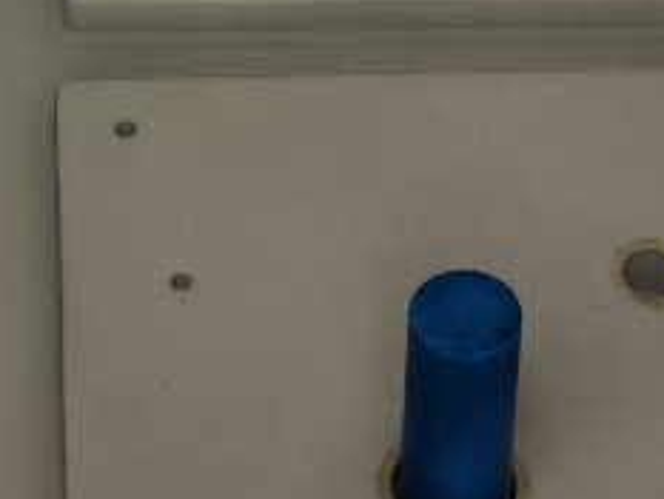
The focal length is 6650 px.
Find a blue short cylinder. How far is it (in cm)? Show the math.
Position in the image: (474, 417)
Edges: (405, 400), (515, 406)
Size in pixels = √((515 − 405)² + (406 − 400)²) = 110 px
True size ≈ 1.5 cm
Distance from the camera = focal length × true size / size in pixels = 6650 × 1.5 / 110 = 90.7 cm
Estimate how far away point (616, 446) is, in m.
0.959
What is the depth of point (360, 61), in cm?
101.4
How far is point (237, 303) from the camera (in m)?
0.971
